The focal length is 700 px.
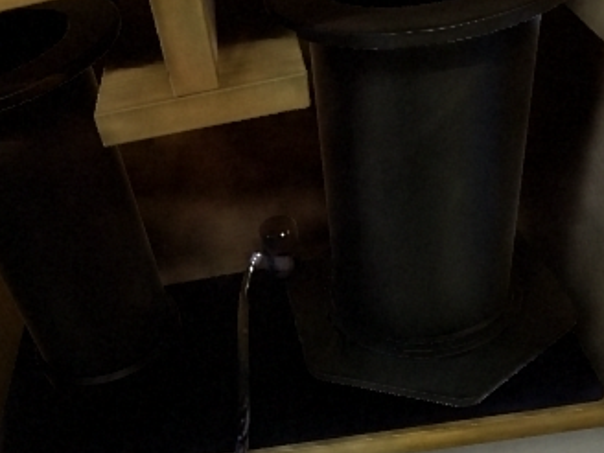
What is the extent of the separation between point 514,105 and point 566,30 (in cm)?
7.1

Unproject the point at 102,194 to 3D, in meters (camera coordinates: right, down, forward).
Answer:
(-0.065, -0.010, 0.225)

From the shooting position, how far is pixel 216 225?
12.81 inches

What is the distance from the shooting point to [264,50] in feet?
0.607

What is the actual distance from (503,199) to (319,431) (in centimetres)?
10.4

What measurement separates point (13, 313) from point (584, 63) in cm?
25.4

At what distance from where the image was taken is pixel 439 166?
0.688 feet

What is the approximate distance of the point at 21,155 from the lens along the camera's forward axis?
20.2 cm

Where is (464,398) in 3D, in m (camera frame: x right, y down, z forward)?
(0.053, 0.058, 0.236)

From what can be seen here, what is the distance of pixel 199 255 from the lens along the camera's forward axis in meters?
0.334

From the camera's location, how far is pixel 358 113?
20.7 cm

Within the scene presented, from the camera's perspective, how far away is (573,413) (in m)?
0.259

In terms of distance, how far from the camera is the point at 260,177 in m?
0.314
